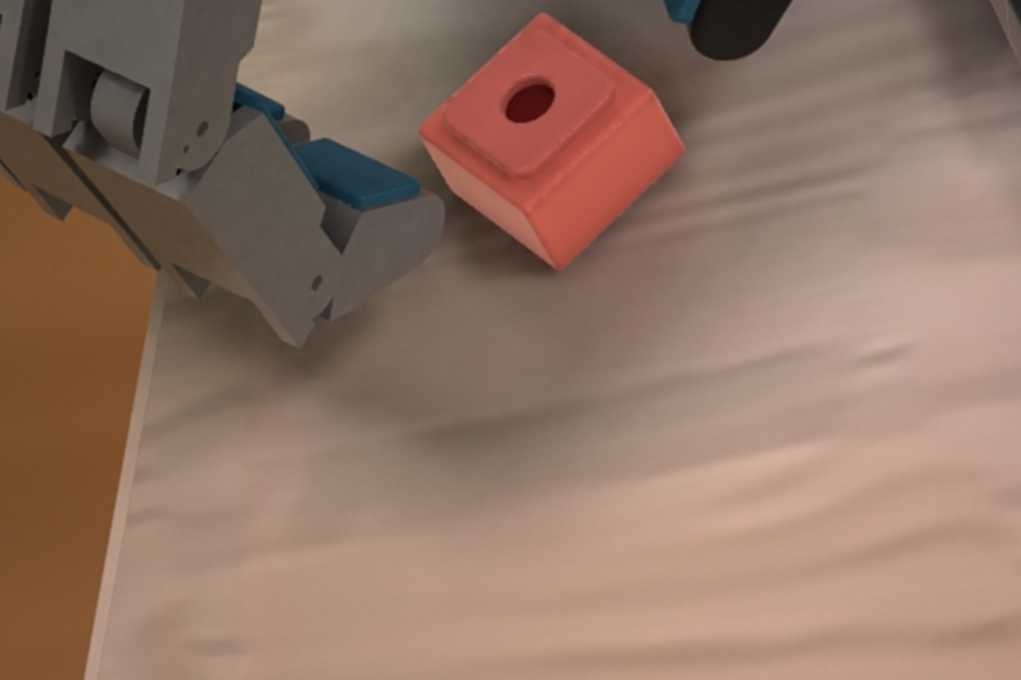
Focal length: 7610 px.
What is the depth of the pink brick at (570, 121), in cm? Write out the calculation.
Physical size ≈ 3.8 cm
Endpoints: (478, 209), (624, 70)
Apparent size = √((624 − 478)² + (209 − 70)²) = 202 px
Depth = focal length × physical size ÷ apparent size = 7610 × 3.8 ÷ 202 = 143.2 cm
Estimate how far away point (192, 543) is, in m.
1.334
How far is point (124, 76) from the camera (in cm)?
124.1
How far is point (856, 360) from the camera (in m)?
1.310
